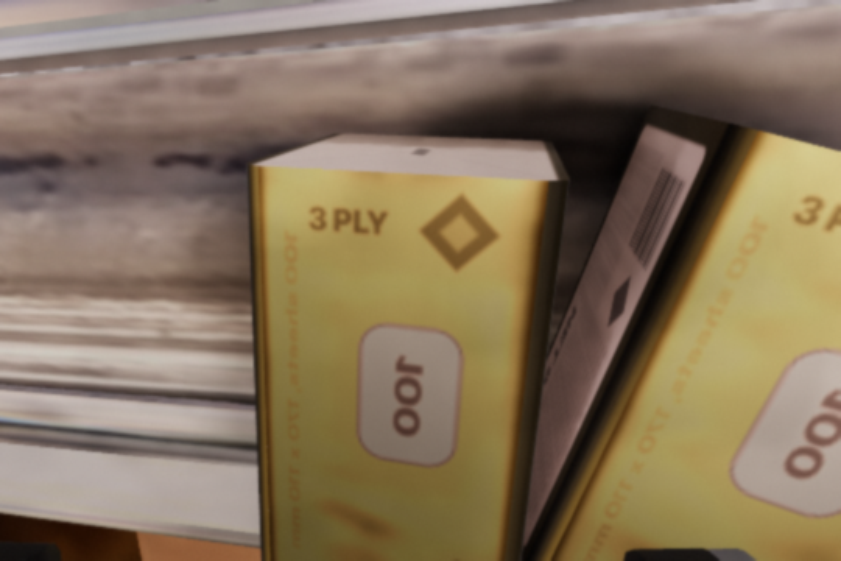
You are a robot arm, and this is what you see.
Along where the gripper points, the separation between its tips and the gold box at 453,278 is 4.8 cm.
Pixel 724,5 lies ahead of the gripper tips, along the gripper axis, by 9.9 cm.
The forward distance from the fingertips along the gripper's pointing direction to pixel 315,25 is 6.9 cm.
